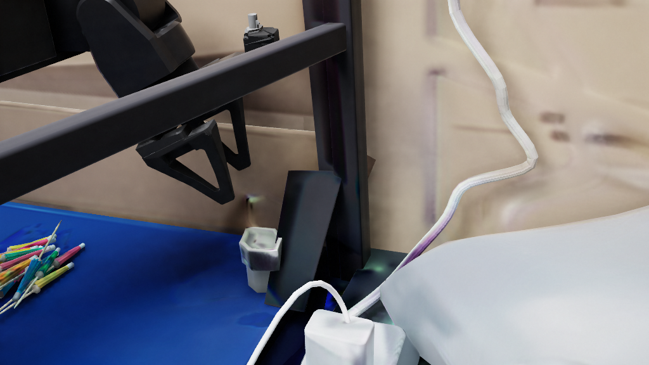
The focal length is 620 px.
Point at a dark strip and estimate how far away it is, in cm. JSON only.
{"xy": [307, 208], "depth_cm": 59.2}
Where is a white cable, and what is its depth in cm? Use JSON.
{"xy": [527, 142], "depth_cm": 53.0}
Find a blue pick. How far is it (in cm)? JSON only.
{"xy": [31, 269], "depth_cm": 62.1}
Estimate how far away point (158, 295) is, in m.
0.610
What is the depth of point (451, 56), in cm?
54.5
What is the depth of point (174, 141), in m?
0.503
